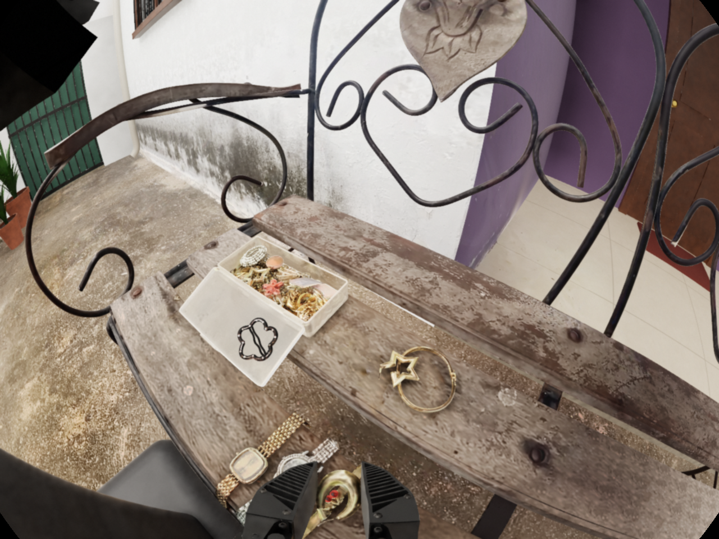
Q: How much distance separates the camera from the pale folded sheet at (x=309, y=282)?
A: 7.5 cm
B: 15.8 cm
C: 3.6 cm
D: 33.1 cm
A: D
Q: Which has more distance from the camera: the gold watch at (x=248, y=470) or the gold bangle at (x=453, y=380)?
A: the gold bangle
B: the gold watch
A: A
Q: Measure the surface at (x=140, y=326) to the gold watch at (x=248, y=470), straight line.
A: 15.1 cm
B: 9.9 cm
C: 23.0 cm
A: C
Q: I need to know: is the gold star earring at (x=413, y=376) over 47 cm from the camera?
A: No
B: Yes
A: A
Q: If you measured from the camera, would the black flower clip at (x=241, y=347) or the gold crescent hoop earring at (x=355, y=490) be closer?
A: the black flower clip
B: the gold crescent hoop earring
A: B
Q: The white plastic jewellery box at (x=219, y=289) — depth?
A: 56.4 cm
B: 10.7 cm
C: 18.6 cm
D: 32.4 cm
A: D
